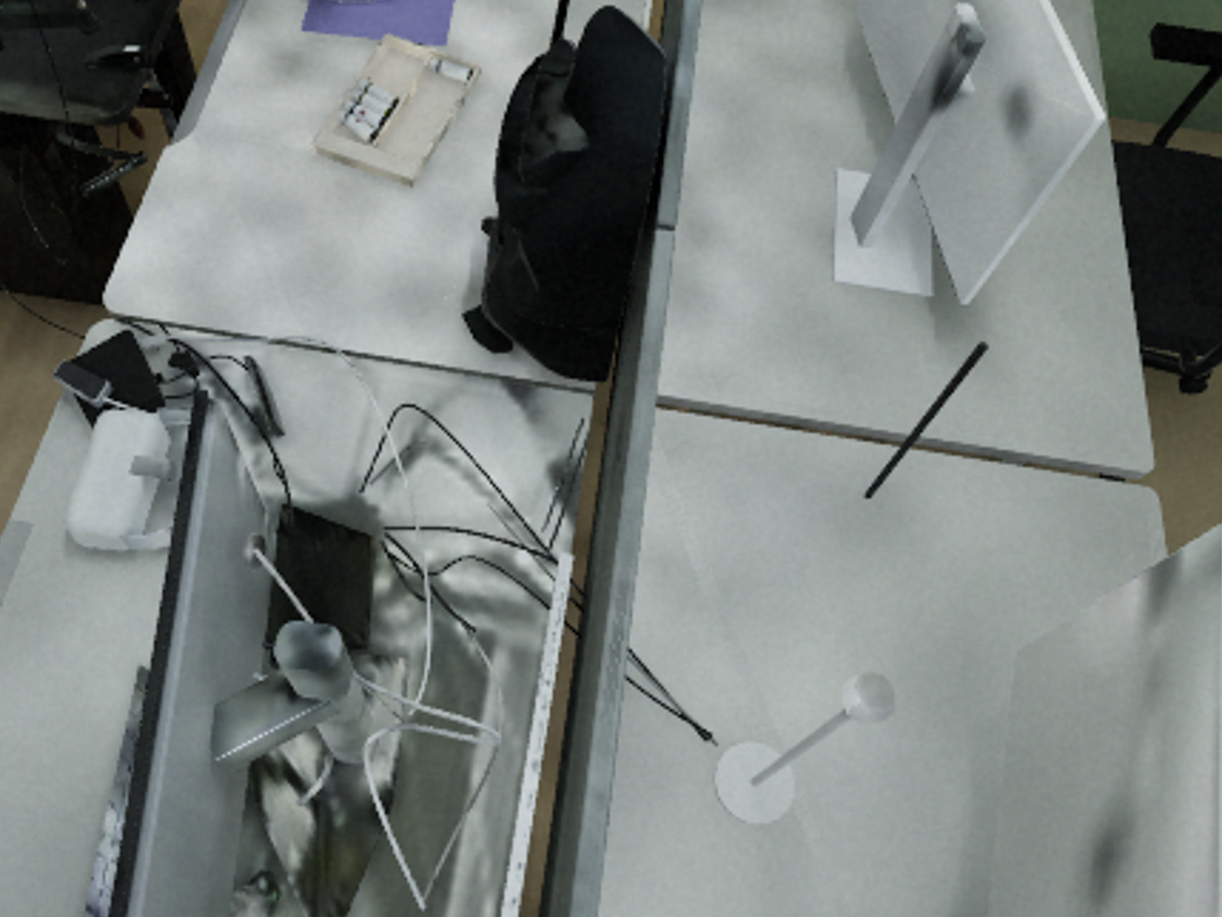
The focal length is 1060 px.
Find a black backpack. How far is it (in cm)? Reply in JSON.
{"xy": [565, 169], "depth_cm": 125.0}
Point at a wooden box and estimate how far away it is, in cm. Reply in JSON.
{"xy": [403, 66], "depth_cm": 184.6}
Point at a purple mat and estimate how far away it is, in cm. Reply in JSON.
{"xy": [431, 12], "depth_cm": 191.0}
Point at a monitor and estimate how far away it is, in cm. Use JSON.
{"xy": [329, 810], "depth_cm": 127.1}
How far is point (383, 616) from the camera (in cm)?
139.2
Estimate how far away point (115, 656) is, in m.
1.350
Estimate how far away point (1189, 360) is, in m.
1.993
